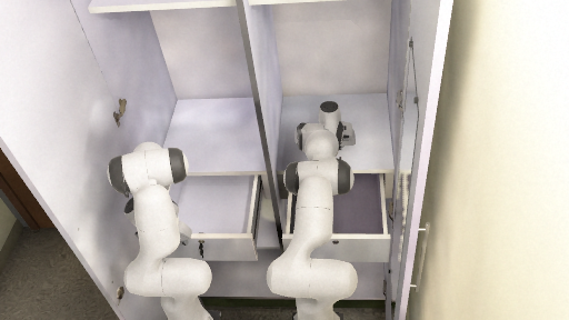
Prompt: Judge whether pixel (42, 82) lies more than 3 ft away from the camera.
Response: yes

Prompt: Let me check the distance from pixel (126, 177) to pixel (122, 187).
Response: roughly 0.1 ft

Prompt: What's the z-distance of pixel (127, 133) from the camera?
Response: roughly 6.7 ft

